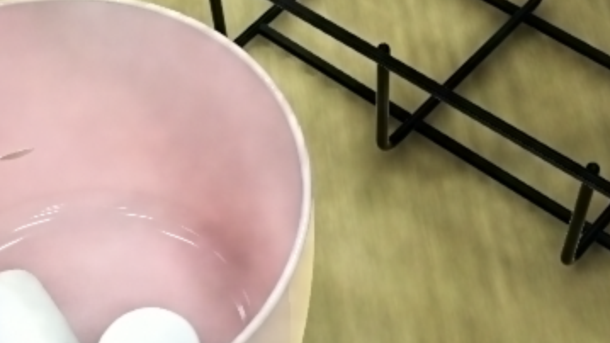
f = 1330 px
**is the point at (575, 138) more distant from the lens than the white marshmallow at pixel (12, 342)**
yes

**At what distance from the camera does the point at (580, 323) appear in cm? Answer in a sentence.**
The z-distance from the camera to the point at (580, 323) is 38.2cm.

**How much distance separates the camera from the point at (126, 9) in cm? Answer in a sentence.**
From where the picture was taken, the point at (126, 9) is about 33.7cm away.

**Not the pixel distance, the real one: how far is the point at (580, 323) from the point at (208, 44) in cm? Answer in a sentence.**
The point at (580, 323) and the point at (208, 44) are 13.7cm apart.

